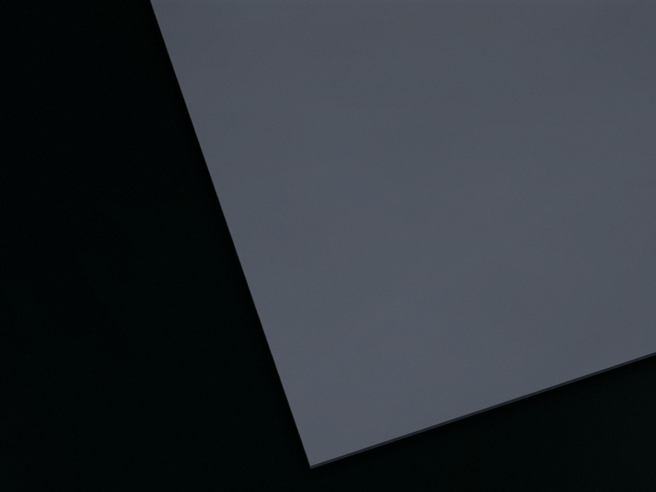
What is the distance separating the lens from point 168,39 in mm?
466

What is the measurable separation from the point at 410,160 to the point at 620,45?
0.161 ft

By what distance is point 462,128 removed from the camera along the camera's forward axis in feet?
1.479

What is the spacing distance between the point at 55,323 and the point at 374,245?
58mm

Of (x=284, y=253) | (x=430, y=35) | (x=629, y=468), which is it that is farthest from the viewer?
(x=430, y=35)

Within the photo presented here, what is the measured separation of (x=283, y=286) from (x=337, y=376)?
0.071 ft

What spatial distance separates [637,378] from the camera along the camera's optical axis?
0.418m

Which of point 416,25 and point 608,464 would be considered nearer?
point 608,464

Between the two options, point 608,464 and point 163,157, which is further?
point 163,157

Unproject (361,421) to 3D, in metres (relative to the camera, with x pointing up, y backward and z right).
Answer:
(-0.029, -0.410, 0.006)

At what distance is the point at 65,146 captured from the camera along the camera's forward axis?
452 millimetres

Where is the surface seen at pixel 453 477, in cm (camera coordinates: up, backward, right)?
(-3.8, -40.6, 2.1)

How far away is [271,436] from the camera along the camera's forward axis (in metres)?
0.412

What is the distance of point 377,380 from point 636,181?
0.064m

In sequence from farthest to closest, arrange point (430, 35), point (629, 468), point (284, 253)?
point (430, 35), point (284, 253), point (629, 468)

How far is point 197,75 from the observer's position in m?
0.460

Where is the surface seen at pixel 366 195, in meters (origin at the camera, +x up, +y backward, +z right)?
(0.009, -0.441, 0.007)

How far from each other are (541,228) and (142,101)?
80 millimetres

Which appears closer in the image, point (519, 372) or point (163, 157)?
point (519, 372)

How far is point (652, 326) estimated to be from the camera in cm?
42.2

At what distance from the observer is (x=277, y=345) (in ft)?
1.379

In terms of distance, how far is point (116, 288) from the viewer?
431 millimetres
